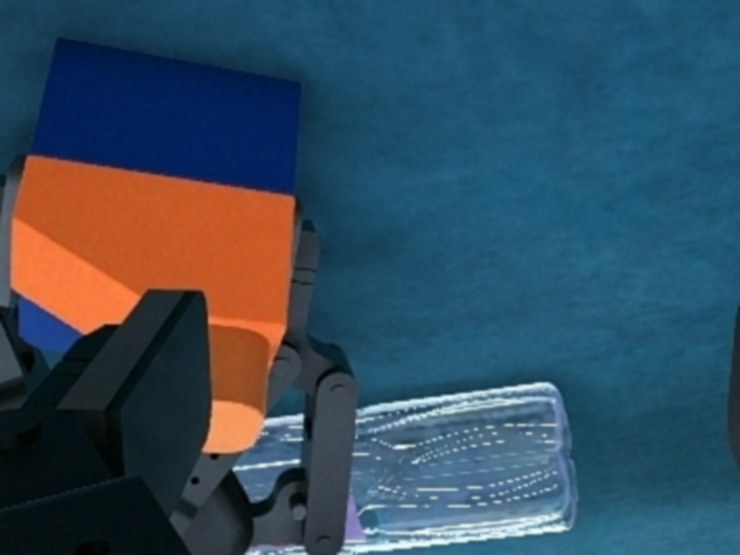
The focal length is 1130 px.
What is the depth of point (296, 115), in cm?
29.9
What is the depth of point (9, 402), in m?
0.298
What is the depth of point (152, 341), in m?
0.131
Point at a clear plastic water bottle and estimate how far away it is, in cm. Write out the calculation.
Position in the image: (504, 450)
Endpoints: (444, 395), (460, 542)
Size in the image = sqrt((460 - 444)^2 + (542 - 395)^2) = 148 px
True size: about 5.7 cm
Depth = focal length * true size / size in the image = 1130 * 5.7 / 148 = 43.5 cm
